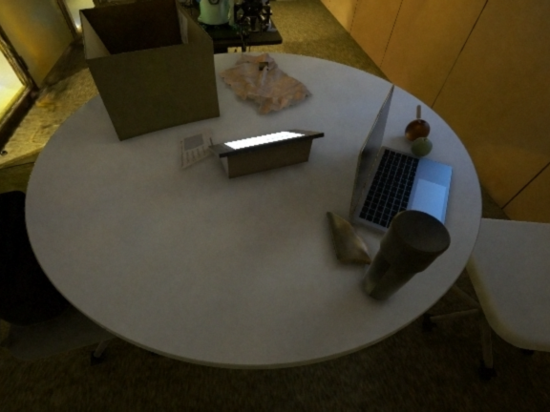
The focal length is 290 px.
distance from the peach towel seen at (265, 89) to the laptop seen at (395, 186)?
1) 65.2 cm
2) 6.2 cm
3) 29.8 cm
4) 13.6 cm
1
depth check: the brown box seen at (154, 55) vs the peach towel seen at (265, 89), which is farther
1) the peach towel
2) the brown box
1
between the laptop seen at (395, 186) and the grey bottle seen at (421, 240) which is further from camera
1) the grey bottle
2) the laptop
2
